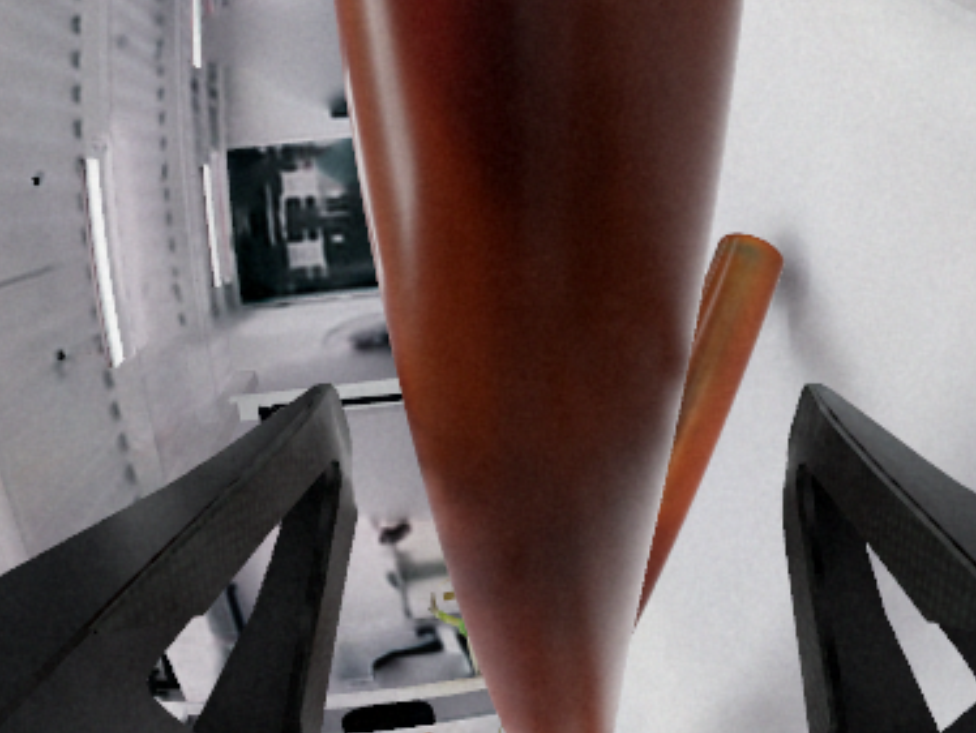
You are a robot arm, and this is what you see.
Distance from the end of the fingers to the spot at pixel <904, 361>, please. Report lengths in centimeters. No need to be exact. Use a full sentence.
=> The Euclidean distance from the gripper fingertips to the spot at pixel <904, 361> is 8cm.
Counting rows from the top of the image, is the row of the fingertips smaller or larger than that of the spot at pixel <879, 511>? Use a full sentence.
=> The row number is smaller for the fingertips.
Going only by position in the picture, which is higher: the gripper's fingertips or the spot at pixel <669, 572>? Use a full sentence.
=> The gripper's fingertips are higher in the picture.
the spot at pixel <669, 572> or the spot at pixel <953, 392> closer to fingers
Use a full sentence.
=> The fingertips lie closer to one of the spot at pixel <669, 572> and the spot at pixel <953, 392>: the spot at pixel <953, 392>.
